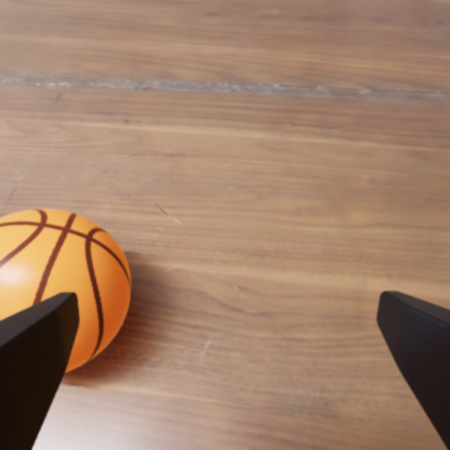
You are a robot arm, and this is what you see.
To center the point at [202, 435] on the gripper's axis, what sideways and vertical motion is required? Answer: 0.004 meters left / 0.170 meters down.
What distance separates the point at [202, 435] from the camera? Answer: Roughly 0.274 meters.
Give the straight-line distance between the point at [124, 187] and the tool tip. Answer: Roughly 0.311 meters.
sideways offset the point at [25, 254] vs gripper Answer: 0.110 meters left.
After going 0.072 meters forward, am I still short of the point at [25, 254]? Reply YES or NO. Answer: YES.
